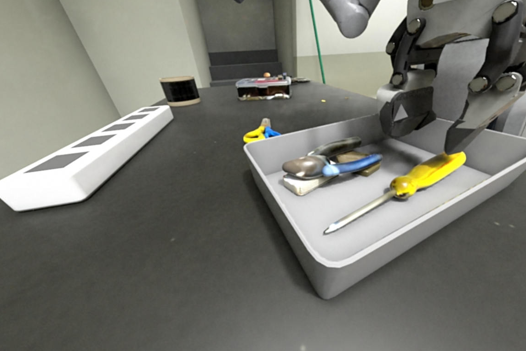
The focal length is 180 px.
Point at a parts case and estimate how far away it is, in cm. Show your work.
Pixel: (251, 88)
Edge pixels: (237, 89), (290, 87)
Size in pixels = √((290 - 237)² + (89 - 87)²) = 53 px
Real size ≈ 15.5 cm
Depth = focal length · real size / size in pixels = 180 · 15.5 / 53 = 52.6 cm
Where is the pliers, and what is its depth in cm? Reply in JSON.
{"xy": [314, 166], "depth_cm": 14.6}
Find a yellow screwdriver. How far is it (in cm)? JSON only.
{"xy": [424, 172], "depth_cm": 14.6}
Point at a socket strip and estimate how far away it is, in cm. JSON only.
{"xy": [76, 178], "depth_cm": 16.1}
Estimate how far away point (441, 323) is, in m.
0.08
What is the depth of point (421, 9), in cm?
11.9
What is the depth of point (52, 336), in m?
0.09
